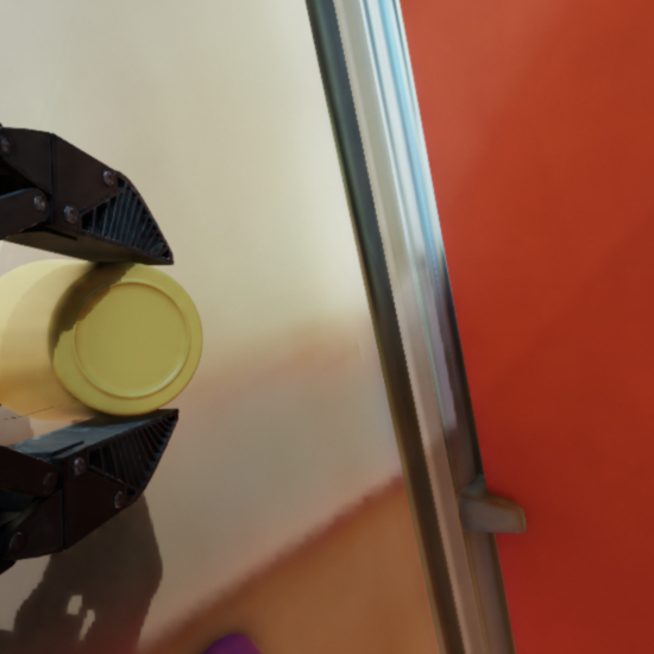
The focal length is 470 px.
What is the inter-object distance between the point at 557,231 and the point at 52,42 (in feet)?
1.386

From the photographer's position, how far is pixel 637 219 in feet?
1.251

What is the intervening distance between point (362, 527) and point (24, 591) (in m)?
0.327

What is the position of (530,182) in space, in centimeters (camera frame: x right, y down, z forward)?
(18.7, -13.2, 42.9)

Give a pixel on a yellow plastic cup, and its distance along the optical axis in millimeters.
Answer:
(134, 316), 161 millimeters

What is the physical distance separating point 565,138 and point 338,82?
0.239 metres

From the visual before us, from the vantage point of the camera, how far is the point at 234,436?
406 millimetres

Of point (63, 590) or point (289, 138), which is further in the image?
point (289, 138)

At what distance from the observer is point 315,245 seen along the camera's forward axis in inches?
18.88

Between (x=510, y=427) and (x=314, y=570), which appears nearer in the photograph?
(x=314, y=570)

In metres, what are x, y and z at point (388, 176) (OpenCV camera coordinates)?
(0.065, -0.160, 0.500)

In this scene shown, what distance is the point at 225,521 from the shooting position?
0.398 metres

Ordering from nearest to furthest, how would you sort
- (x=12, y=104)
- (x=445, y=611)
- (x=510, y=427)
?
(x=12, y=104) < (x=510, y=427) < (x=445, y=611)

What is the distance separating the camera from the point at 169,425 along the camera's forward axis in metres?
0.180

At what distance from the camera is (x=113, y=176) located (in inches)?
5.76

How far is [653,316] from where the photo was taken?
393mm

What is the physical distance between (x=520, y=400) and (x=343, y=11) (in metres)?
0.441

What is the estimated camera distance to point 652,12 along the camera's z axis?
0.341 m
